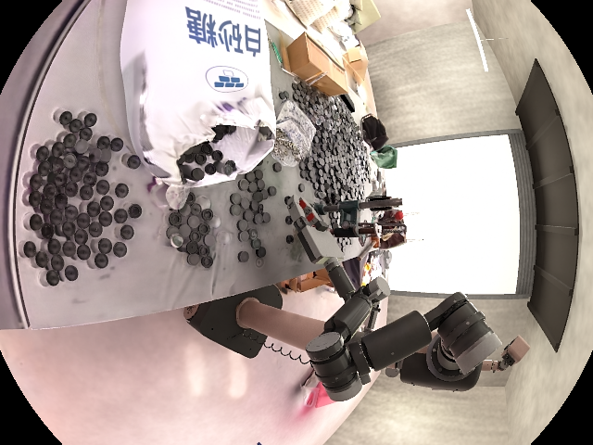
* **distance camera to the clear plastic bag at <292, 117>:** 813 mm
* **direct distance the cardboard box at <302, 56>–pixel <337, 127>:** 460 mm
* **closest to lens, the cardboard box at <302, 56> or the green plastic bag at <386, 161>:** the cardboard box
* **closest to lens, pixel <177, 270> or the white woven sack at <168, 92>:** the white woven sack at <168, 92>
